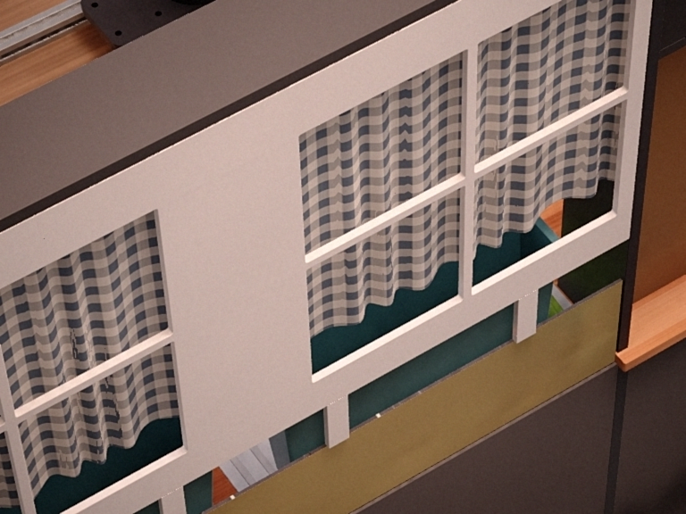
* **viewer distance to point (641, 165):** 1.98 m
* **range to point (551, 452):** 2.22 m
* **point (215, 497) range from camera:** 2.09 m
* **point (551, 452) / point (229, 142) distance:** 0.64 m
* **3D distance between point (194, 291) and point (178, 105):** 0.16 m
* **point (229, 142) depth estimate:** 1.67 m
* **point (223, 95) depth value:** 1.65 m
